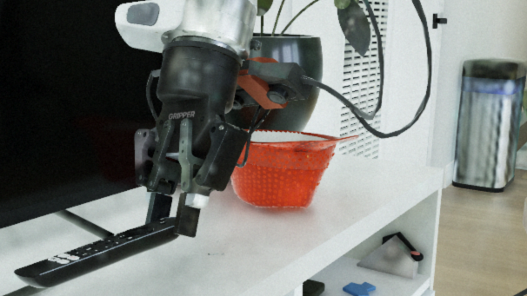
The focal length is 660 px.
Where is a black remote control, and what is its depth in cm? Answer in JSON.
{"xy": [104, 247], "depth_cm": 54.1}
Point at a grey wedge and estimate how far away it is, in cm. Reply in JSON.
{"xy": [386, 255], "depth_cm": 121.5}
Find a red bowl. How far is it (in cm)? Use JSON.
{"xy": [289, 174], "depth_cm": 86.7}
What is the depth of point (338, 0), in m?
1.041
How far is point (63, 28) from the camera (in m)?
0.749
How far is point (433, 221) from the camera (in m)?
1.191
